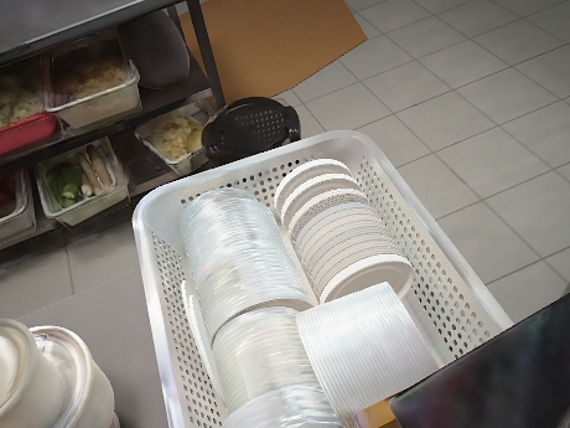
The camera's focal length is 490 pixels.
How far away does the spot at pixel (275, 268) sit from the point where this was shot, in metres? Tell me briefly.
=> Around 0.57 metres.
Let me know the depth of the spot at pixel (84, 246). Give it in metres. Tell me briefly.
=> Around 1.96 metres.
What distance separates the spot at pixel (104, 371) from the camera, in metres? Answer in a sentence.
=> The depth is 0.65 metres.
